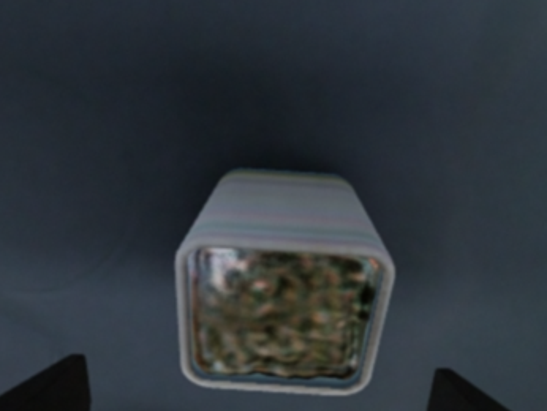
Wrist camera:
Figure out whether the square white pot seen at [258, 283] or point [452, 403] is nearer the camera.
point [452, 403]

Straight-line distance, point [312, 190] to the square white pot seen at [258, 283]?
3.1cm

What's the as-the-crow-flies distance from point [373, 301] to point [225, 261]?
3.7cm

Tell me the distance between the camera and point [312, 190].
13.9cm

depth from camera for point [22, 394]
8.5cm

What distance separates point [225, 261] from the camera?
12.0cm

Point [22, 394] to point [452, 403], how far?
7.6cm

Find the depth of point [233, 296].
12.6cm

